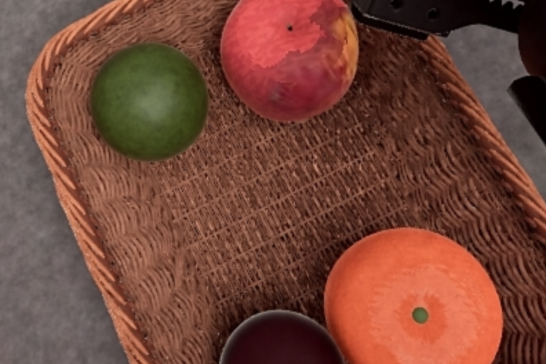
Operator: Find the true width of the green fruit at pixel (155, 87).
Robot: 64 mm
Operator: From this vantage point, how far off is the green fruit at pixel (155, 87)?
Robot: 312 mm
